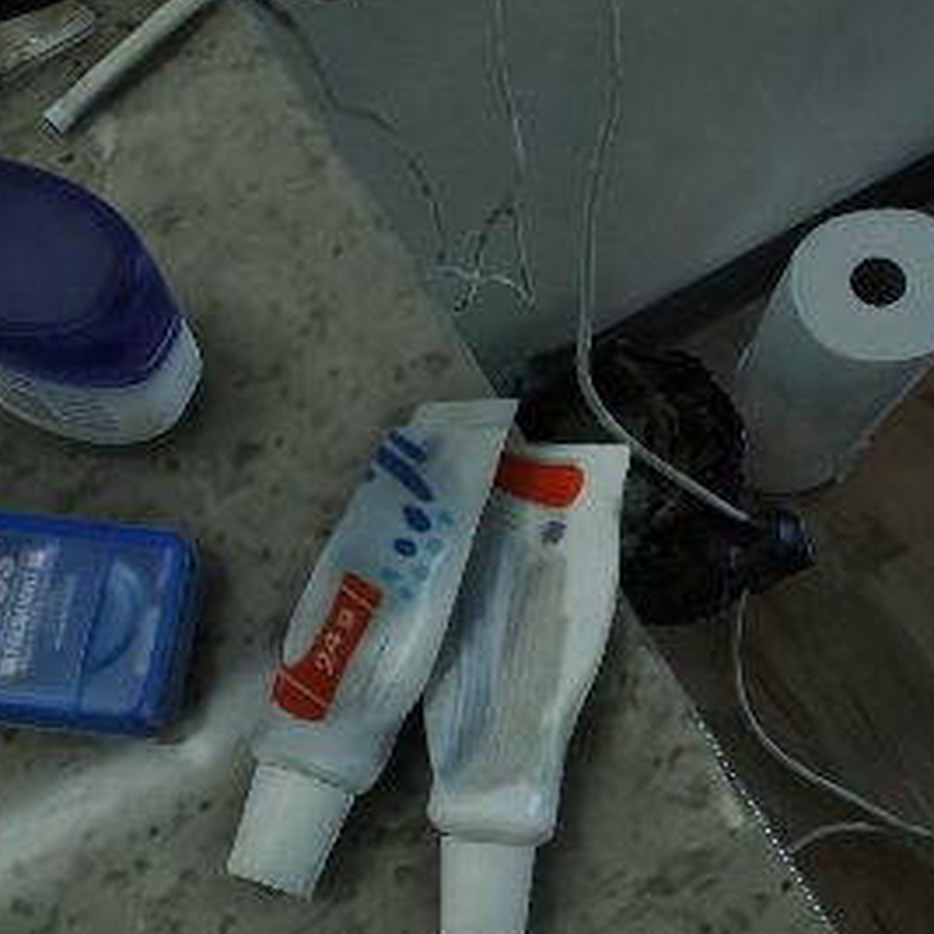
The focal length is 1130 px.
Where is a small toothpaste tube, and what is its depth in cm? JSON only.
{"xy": [393, 592], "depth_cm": 21.5}
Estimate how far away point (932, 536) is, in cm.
112.7
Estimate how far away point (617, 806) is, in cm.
22.2
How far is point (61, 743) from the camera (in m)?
0.225
